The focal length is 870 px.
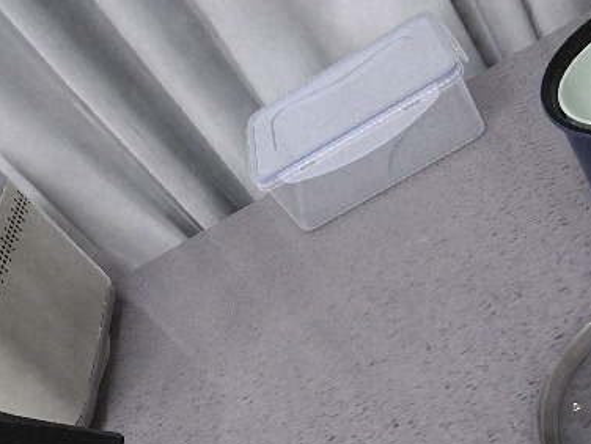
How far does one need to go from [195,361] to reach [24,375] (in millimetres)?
140

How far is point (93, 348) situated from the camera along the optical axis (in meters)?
0.800

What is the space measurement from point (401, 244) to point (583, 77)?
0.192 metres

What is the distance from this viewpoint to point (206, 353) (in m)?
0.752

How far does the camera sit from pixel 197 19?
844mm

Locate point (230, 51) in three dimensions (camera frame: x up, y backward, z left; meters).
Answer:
(0.162, -0.837, 0.062)

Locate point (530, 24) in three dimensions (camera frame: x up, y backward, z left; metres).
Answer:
(0.190, -0.836, -0.226)

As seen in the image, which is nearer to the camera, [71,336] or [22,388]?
[22,388]

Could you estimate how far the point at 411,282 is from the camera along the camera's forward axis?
66.9cm

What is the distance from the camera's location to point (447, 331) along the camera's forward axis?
61.0cm

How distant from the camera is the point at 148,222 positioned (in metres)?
0.906

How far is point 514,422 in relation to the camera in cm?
52.2

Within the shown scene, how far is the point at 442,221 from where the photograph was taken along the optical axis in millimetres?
702

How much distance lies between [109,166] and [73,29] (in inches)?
5.38

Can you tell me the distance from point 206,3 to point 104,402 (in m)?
0.373

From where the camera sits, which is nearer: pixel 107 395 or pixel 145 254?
pixel 107 395

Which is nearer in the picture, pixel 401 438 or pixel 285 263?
pixel 401 438
